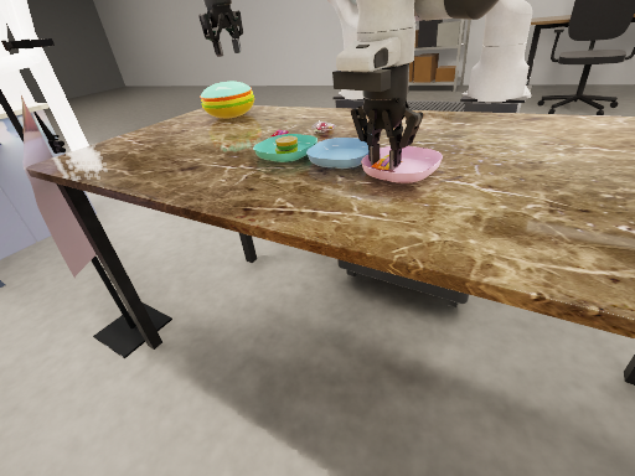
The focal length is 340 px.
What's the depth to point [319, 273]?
1.576 m
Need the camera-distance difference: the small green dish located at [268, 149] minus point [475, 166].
0.191 m
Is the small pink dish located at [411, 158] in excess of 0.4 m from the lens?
yes
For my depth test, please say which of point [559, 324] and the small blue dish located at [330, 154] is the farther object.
point [559, 324]
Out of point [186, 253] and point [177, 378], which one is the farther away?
point [186, 253]
